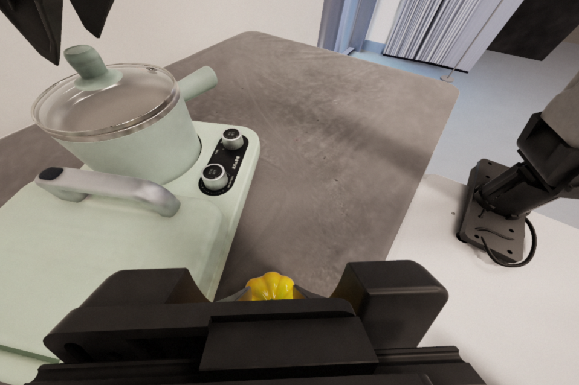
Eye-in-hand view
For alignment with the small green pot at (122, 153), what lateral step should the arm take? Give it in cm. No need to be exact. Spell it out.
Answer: Left: seventeen centimetres
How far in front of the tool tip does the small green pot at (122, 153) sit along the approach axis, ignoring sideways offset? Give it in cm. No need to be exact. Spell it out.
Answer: Twelve centimetres
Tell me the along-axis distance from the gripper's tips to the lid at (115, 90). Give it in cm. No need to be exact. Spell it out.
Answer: Fourteen centimetres
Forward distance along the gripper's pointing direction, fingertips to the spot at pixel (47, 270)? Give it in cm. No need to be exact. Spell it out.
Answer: Three centimetres
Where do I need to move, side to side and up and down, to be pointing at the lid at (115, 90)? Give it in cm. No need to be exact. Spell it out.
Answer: Left: seventeen centimetres, up: fifteen centimetres
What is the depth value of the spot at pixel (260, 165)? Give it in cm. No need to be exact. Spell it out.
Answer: Thirty-seven centimetres
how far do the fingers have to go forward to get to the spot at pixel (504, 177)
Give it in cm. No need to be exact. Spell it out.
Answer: Fifteen centimetres
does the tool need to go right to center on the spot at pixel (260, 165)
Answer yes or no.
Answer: No
